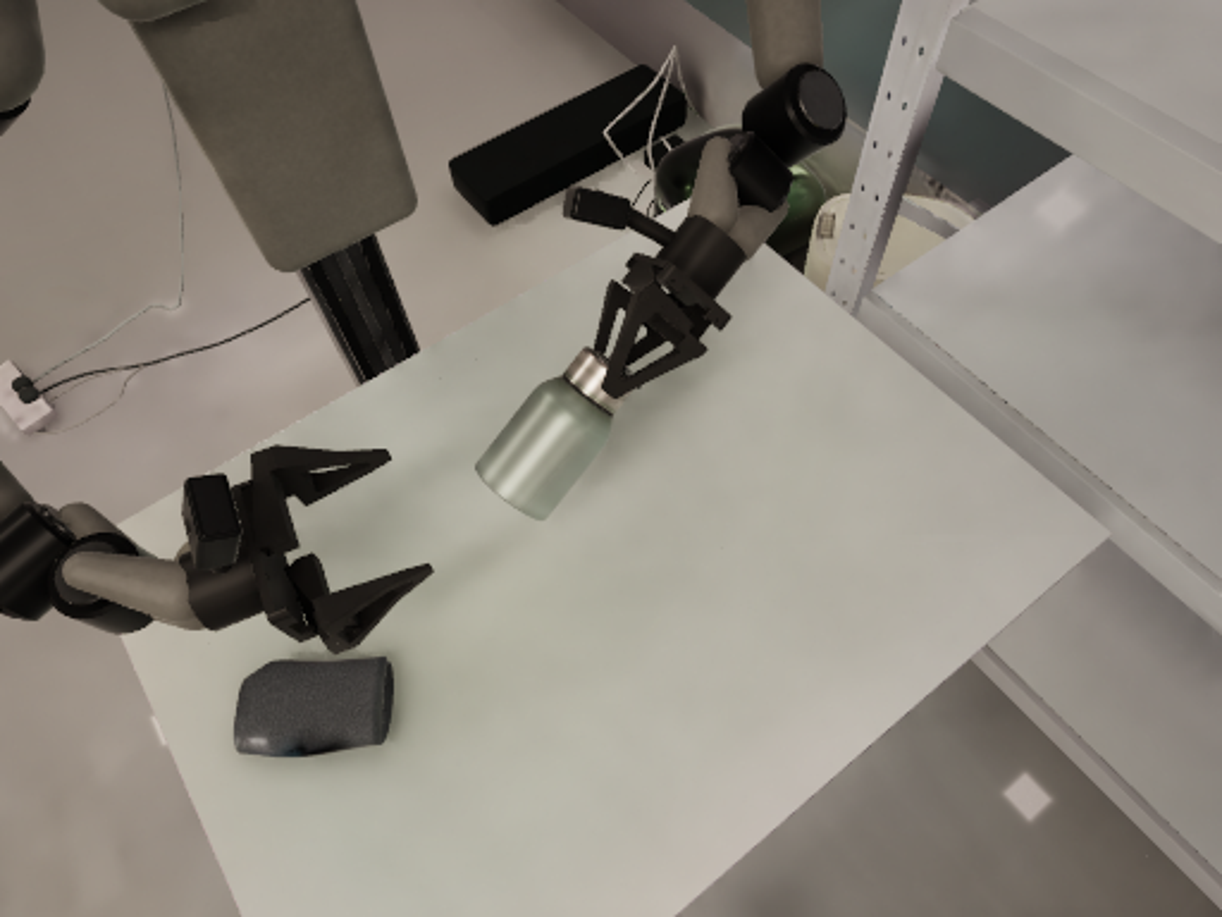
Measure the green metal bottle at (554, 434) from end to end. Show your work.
Physical size ≈ 9.8 cm
Edge pixels: (503, 500), (584, 398)
Size in pixels = √((584 - 503)² + (500 - 398)²) = 130 px
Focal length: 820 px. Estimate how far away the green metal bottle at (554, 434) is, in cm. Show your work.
Depth = focal length × physical size / size in pixels = 820 × 9.8 / 130 = 61.8 cm
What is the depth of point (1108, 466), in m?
0.930
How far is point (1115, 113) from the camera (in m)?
0.671
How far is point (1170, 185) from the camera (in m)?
0.665
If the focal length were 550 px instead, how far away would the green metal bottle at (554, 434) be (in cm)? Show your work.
Depth = focal length × physical size / size in pixels = 550 × 9.8 / 130 = 41.5 cm
